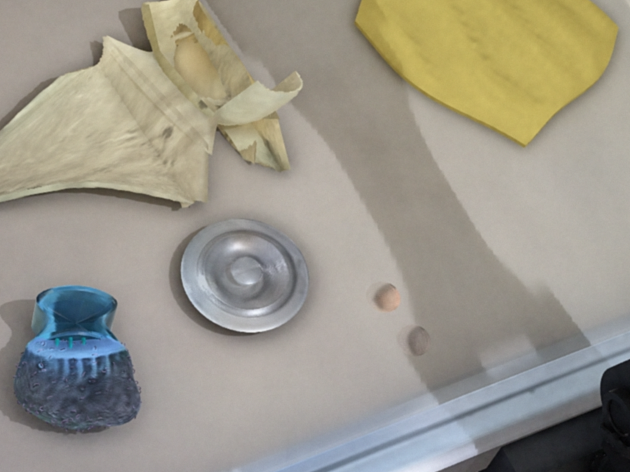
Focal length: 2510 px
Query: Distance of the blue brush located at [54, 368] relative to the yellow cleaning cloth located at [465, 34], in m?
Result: 0.42 meters
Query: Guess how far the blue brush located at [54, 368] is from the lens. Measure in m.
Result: 1.57 meters
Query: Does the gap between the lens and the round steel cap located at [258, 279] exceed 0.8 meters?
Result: Yep
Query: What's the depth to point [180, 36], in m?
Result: 1.76 meters
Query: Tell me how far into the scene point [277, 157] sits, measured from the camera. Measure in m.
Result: 1.73 meters
